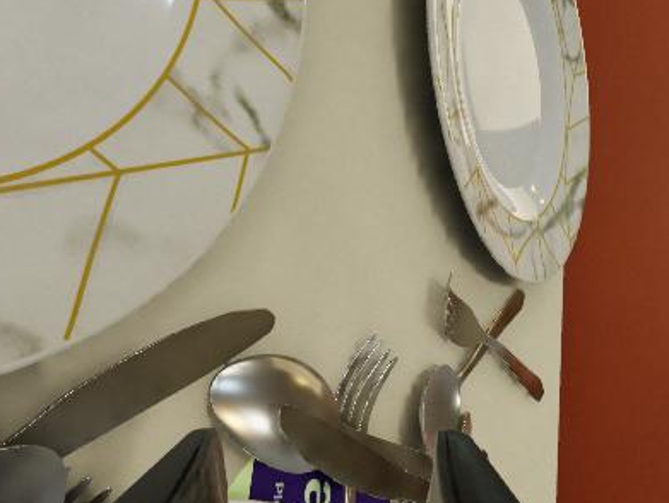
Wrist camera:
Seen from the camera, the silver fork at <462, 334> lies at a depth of 0.346 metres.
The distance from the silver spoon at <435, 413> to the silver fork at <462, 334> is 0.048 metres.
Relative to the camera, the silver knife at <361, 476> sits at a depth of 0.242 metres.
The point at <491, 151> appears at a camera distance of 0.380 metres.
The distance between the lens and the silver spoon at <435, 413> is 0.319 metres.
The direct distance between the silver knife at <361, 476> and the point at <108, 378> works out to 0.108 metres.
